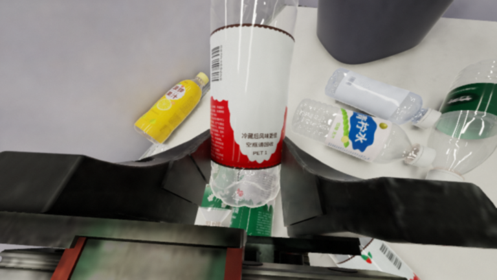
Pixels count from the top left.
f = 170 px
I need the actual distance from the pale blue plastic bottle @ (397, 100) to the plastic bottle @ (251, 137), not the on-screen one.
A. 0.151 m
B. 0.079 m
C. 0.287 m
C.
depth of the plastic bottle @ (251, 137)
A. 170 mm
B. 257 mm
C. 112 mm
C.
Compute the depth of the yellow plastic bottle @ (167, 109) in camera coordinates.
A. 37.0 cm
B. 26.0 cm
A.
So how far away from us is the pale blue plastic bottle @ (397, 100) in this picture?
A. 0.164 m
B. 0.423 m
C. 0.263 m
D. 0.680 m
C.
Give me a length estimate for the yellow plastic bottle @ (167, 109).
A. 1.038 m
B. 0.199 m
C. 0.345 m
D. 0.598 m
B.
